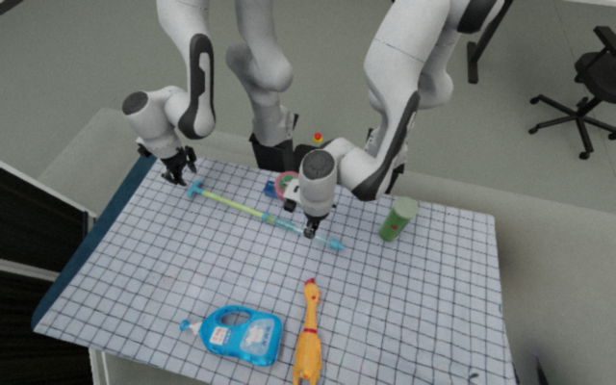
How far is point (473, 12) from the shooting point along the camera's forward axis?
1.573ft

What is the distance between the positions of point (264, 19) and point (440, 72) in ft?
1.66

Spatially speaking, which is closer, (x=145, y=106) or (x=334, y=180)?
(x=334, y=180)

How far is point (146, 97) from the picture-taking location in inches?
26.01

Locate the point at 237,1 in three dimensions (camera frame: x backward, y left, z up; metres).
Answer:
(-0.720, 0.191, 0.515)

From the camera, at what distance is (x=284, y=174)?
970mm

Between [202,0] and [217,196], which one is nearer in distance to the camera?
[202,0]

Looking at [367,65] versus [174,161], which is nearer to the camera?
[367,65]

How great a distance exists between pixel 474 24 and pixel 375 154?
59.0 cm

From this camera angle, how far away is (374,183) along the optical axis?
57.9 cm

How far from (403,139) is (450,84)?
1.280ft

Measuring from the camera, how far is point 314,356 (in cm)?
72.2

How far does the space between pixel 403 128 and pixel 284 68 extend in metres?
0.48

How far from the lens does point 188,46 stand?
24.03 inches

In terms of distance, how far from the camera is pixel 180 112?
687 millimetres

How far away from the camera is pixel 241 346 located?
0.73 meters

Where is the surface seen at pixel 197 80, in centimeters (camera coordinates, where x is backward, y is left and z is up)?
(-64.6, 26.7, 27.1)
